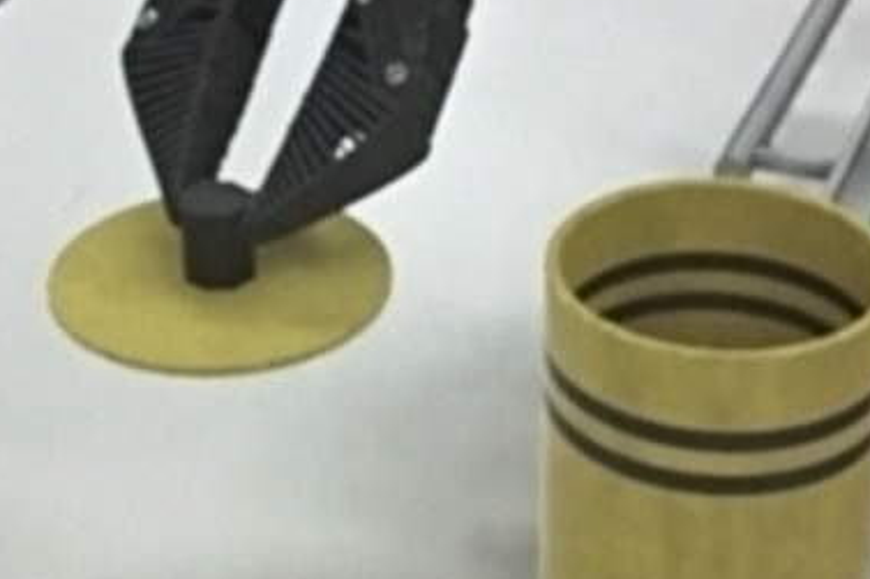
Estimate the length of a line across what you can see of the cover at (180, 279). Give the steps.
Real span ~ 8.8 cm
Edges: (48, 279), (394, 279)
Span in the image = 394 - 48 = 346 px
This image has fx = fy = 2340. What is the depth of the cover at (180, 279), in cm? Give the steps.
Depth = focal length * real span / span in the image = 2340 * 8.8 / 346 = 59.5 cm
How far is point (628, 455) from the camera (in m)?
0.543
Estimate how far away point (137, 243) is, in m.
0.608
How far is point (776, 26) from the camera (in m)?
0.917
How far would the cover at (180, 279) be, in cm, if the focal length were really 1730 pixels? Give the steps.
Depth = focal length * real span / span in the image = 1730 * 8.8 / 346 = 44.0 cm
